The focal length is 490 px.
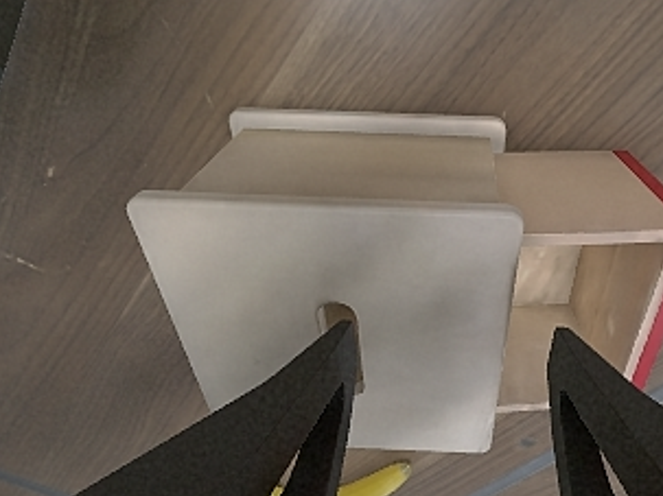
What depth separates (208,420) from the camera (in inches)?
2.82

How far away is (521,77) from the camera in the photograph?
0.248 m

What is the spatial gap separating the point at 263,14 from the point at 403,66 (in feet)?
0.234

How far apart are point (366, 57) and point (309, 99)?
0.039m

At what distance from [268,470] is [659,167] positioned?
280mm

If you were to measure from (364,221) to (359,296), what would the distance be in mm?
36

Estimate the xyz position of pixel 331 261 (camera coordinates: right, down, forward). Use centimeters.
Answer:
(0.3, 0.6, 19.9)

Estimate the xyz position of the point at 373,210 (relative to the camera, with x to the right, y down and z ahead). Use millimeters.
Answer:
(18, -13, 183)

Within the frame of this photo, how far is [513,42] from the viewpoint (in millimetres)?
241

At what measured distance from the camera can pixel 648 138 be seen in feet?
0.803

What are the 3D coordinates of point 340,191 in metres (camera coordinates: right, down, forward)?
(0.007, -0.023, 0.215)

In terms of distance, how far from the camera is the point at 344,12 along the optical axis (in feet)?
0.840

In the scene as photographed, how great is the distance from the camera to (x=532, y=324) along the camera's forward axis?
0.964 feet

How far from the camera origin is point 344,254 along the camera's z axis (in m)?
0.196

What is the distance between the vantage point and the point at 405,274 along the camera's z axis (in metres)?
0.194

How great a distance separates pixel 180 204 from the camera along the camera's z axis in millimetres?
201
